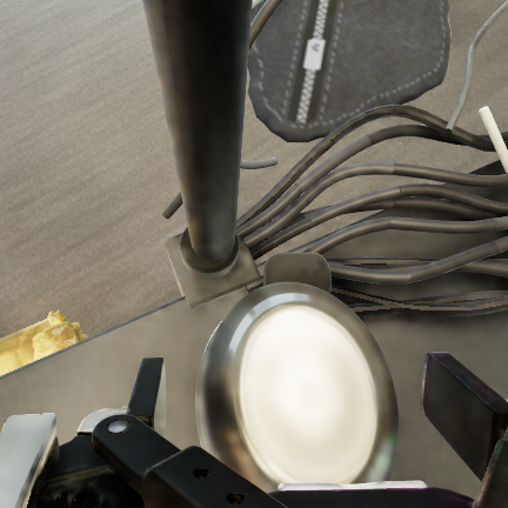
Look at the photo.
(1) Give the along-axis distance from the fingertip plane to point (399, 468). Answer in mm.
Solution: 6
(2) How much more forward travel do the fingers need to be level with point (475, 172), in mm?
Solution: 71
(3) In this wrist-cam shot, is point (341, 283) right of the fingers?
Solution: Yes
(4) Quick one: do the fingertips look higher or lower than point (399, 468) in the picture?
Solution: Higher
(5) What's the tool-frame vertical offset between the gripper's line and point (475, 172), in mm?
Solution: 65 up
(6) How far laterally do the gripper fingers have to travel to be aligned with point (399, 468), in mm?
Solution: 47 right
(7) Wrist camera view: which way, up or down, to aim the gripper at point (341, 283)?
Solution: up
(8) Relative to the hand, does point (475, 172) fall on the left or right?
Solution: right
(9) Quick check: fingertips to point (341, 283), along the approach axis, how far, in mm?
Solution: 45
